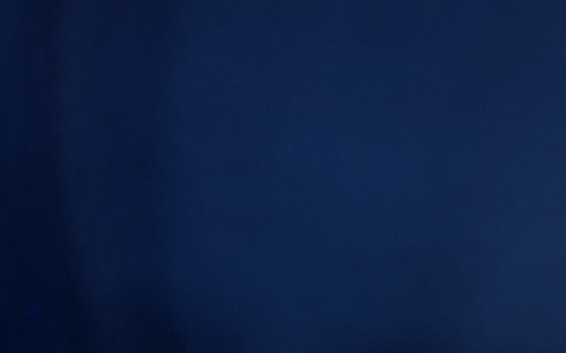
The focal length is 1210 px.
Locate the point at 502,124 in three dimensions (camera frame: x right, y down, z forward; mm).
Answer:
(22, -5, 120)

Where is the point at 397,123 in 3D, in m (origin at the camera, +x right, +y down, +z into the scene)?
(0.011, -0.005, 0.121)

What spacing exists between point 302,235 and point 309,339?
1.5 centimetres

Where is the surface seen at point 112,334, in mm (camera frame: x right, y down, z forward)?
(-19, 18, 137)

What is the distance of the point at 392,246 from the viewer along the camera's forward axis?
0.129 meters

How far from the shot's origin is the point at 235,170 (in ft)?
0.410

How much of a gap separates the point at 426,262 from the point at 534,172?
0.052ft

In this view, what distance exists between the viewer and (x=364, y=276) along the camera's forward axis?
13.1 cm

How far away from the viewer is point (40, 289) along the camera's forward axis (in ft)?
0.417

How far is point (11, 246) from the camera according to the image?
121 millimetres

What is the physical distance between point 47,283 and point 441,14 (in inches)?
1.95

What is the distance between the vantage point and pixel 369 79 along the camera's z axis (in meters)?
0.118

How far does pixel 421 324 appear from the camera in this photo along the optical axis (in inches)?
5.30

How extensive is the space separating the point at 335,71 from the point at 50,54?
0.027 meters

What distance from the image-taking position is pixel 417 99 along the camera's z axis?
0.119m

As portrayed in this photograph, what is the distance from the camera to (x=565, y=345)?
0.135 m
